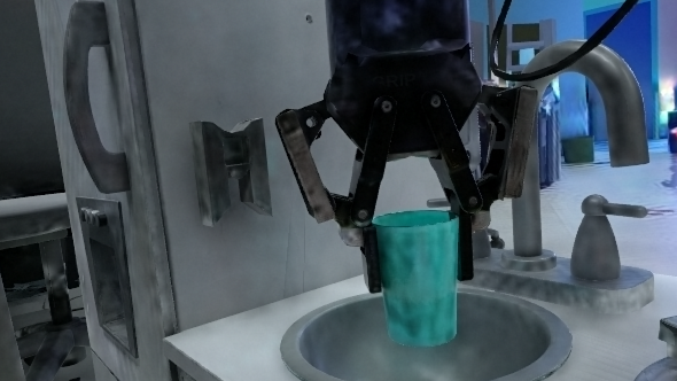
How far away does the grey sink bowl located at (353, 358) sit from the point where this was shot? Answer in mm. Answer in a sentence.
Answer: The estimated depth of the grey sink bowl located at (353, 358) from the camera is 358 mm.
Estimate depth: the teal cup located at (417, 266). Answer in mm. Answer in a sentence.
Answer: The camera is separated from the teal cup located at (417, 266) by 271 mm.
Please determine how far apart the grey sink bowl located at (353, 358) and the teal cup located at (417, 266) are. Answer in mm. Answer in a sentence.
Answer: The distance of the grey sink bowl located at (353, 358) from the teal cup located at (417, 266) is about 120 mm.
